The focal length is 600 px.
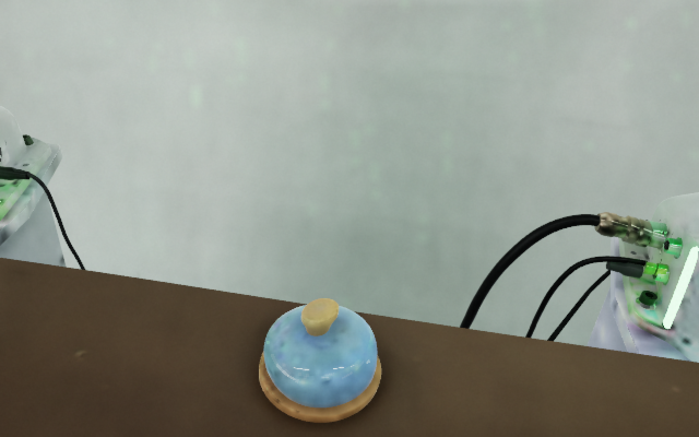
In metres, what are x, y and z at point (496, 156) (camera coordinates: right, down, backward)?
(0.217, -0.091, -0.889)

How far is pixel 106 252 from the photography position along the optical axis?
1.115 meters

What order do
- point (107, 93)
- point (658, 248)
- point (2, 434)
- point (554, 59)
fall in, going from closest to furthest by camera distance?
1. point (2, 434)
2. point (658, 248)
3. point (554, 59)
4. point (107, 93)

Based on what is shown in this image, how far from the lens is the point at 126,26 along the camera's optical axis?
86.2 centimetres

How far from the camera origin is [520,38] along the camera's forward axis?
78.9 cm

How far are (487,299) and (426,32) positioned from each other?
476 mm

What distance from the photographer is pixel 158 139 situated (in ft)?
3.147

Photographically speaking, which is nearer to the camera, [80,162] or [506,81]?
[506,81]

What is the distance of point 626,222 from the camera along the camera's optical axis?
55.5 cm

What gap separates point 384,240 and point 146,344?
0.689 metres

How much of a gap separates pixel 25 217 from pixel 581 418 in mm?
552

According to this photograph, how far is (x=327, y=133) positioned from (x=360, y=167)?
0.246 feet

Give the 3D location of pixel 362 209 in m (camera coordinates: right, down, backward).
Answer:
(0.020, -0.015, -0.976)

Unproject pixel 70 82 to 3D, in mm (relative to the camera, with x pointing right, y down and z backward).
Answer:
(-429, -209, -926)

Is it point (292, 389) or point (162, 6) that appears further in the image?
point (162, 6)

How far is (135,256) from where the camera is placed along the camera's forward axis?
1108 mm

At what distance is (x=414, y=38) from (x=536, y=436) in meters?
0.616

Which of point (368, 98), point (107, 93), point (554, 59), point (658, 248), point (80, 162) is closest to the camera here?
point (658, 248)

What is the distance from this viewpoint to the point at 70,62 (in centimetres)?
90.7

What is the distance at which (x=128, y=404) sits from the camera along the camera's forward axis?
0.304m

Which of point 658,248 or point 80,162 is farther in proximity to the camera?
point 80,162

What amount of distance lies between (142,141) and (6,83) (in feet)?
0.739

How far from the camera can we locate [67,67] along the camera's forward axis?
912mm
